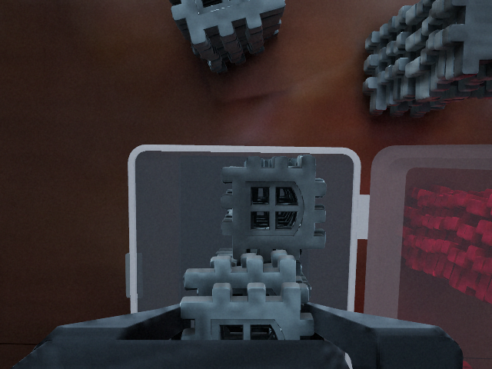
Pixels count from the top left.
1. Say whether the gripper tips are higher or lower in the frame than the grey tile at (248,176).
lower
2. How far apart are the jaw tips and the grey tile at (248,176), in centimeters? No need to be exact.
7
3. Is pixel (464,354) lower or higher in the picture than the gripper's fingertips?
lower
